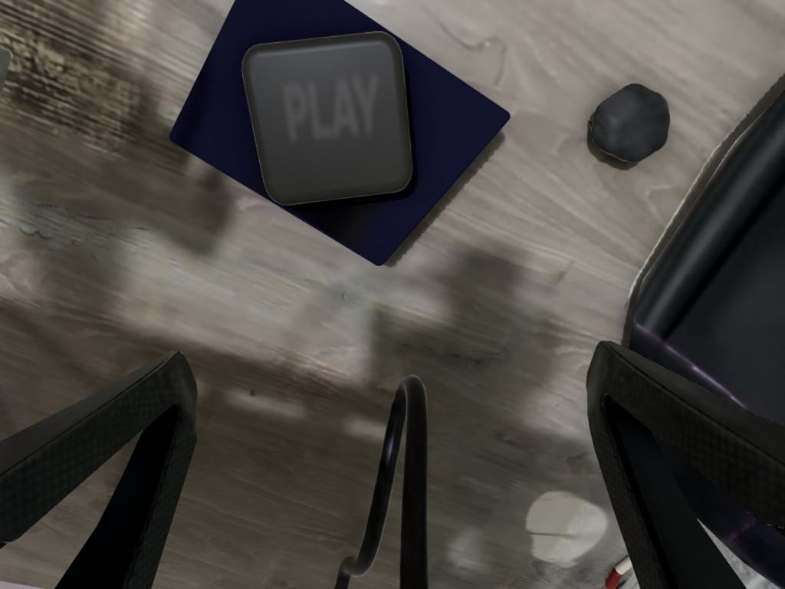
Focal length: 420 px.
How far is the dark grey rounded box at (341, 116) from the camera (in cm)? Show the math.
Physical span ~ 8.6 cm
Endpoints: (252, 127), (407, 109)
Apparent span = sqrt((407 - 252)**2 + (127 - 109)**2) = 156 px
Distance = focal length * physical span / apparent span = 420 * 8.6 / 156 = 23.2 cm
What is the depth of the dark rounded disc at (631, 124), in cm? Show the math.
Physical span ~ 4.9 cm
Endpoints: (611, 94), (652, 154)
Apparent span = sqrt((652 - 611)**2 + (154 - 94)**2) = 73 px
Distance = focal length * physical span / apparent span = 420 * 4.9 / 73 = 28.2 cm
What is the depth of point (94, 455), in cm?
6.9
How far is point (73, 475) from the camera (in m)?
0.064
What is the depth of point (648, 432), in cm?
9.0
